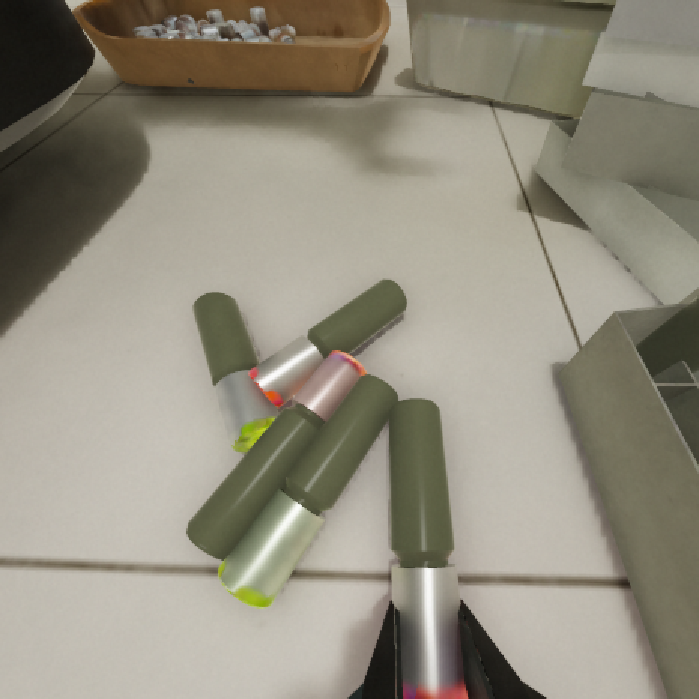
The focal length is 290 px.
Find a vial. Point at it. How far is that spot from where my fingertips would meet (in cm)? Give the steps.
Where the fingertips would meet: at (425, 604), depth: about 8.6 cm
Vial: at (421, 591), depth: about 7.7 cm
Forward = object depth - fingertip depth = 7.7 - 8.6 = -0.9 cm
Right of the fingertips: about -0.2 cm
Down from the fingertips: about -1.1 cm
Straight-line distance = sqrt(forward^2 + right^2 + down^2) = sqrt((-0.9)^2 + (-0.2)^2 + (-1.1)^2) = 1.4 cm
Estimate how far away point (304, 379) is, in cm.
12.1
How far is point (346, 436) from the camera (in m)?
0.102
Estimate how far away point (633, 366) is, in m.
0.092
